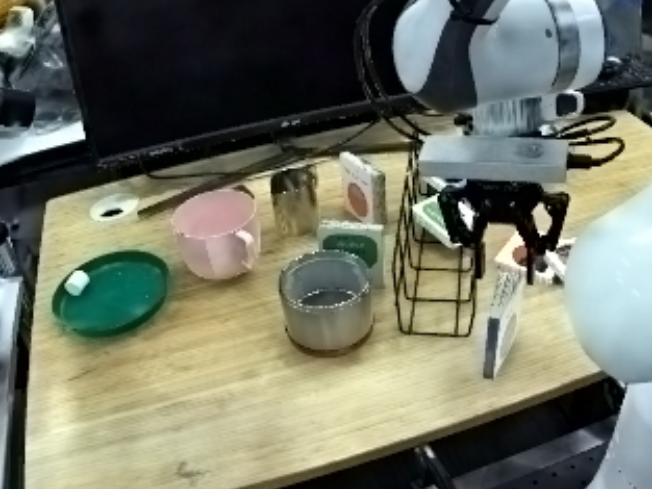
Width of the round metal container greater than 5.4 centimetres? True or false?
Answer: True.
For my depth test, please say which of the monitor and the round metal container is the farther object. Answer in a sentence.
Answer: Given the monitor and the round metal container, the farther one from the lens is the monitor.
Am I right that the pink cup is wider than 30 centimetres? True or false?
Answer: False.
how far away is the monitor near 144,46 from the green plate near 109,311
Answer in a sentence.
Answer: The distance of the green plate near 109,311 from the monitor near 144,46 is about 47 centimetres.
